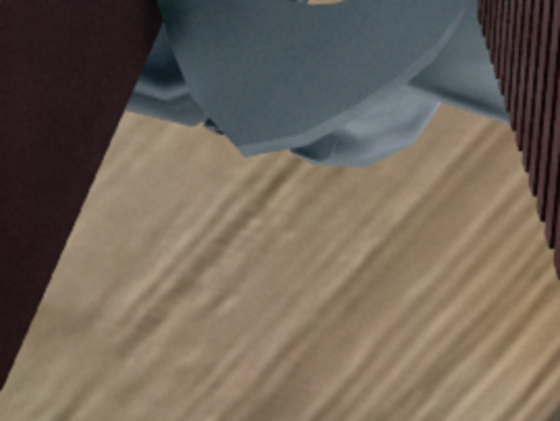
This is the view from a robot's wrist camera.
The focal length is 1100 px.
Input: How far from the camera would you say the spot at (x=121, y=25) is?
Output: 10.2 centimeters
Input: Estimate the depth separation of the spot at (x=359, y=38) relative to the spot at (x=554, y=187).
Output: 3.5 centimeters
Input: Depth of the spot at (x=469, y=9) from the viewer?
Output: 13.1 centimeters
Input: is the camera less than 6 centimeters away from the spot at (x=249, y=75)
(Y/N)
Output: N
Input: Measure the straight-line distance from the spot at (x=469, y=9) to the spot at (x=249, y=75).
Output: 3.2 centimeters
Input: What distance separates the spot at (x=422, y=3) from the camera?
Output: 11.3 centimeters
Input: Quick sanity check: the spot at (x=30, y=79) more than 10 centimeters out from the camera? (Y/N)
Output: N
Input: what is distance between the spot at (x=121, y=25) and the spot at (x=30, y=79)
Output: 3.0 centimeters
